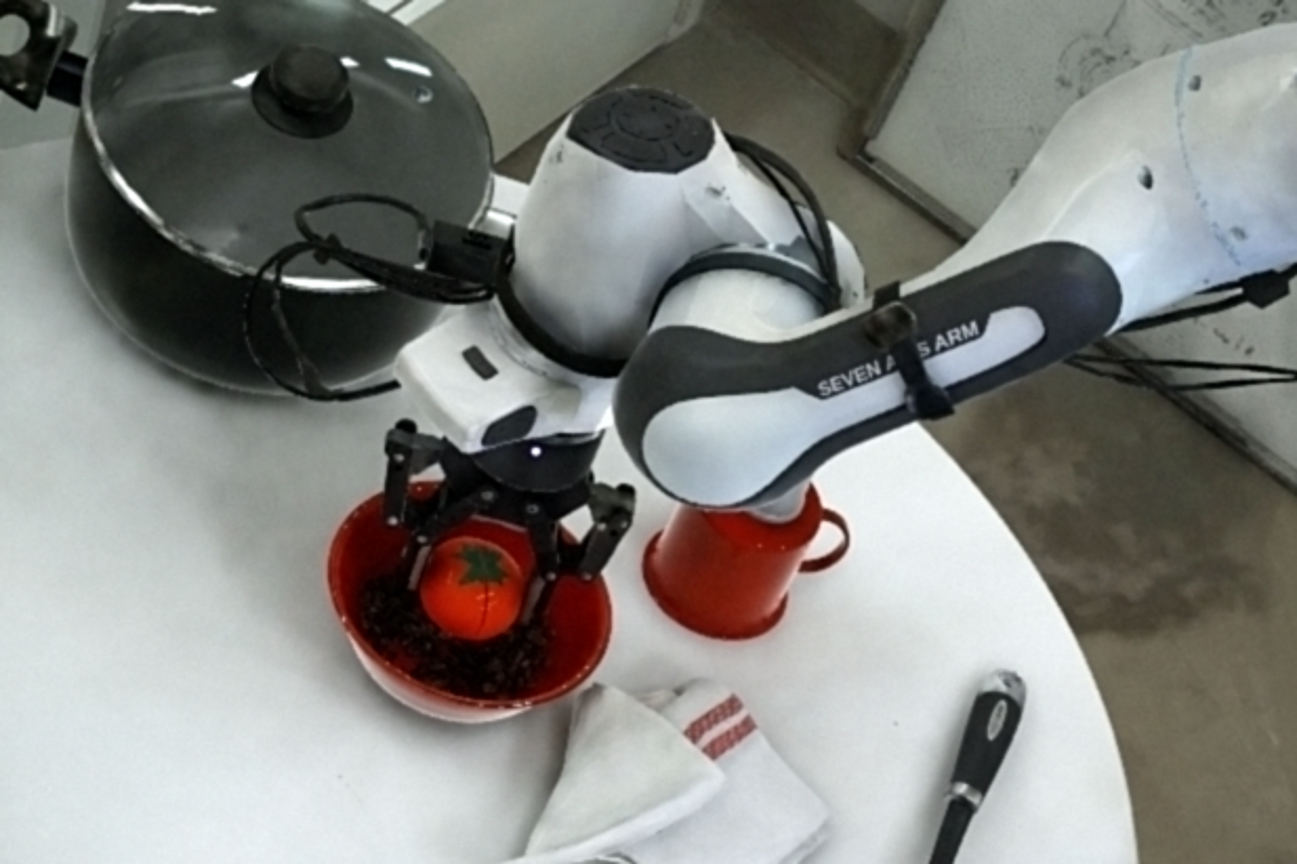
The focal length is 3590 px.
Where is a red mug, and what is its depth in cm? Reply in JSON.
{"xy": [701, 556], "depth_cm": 208.2}
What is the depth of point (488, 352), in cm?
182.7
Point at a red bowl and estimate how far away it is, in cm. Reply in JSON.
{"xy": [368, 549], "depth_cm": 203.4}
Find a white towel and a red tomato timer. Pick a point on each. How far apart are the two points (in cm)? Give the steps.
White towel: pixel (654, 785), depth ≈ 196.1 cm
Red tomato timer: pixel (474, 591), depth ≈ 197.7 cm
Difference across the image ≈ 14.6 cm
Depth difference = 197.7 - 196.1 = 1.6 cm
Distance = sqrt(difference across the image^2 + depth difference^2) = sqrt(14.6^2 + 1.6^2) = 14.7 cm
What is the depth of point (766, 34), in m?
3.605
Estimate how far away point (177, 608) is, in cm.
200.2
